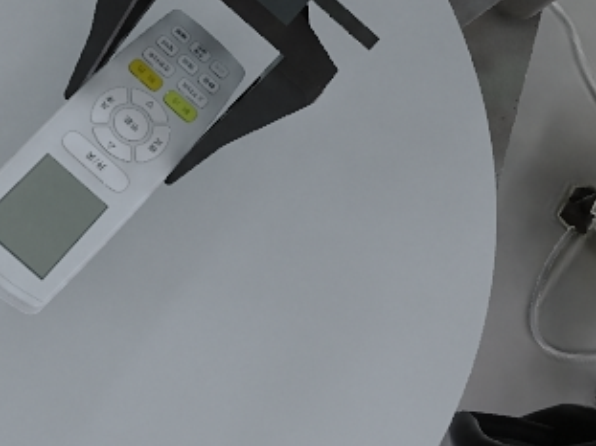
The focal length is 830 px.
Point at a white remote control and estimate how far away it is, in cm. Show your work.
Pixel: (35, 209)
Edge pixels: (52, 116), (143, 202)
Size in the image = sqrt((143 - 52)^2 + (202 - 116)^2) = 125 px
True size ≈ 5.0 cm
Distance from the camera = focal length * true size / size in the image = 830 * 5.0 / 125 = 33.2 cm
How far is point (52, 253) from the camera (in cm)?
31.4
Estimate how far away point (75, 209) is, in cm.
32.3
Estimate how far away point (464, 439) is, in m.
0.643
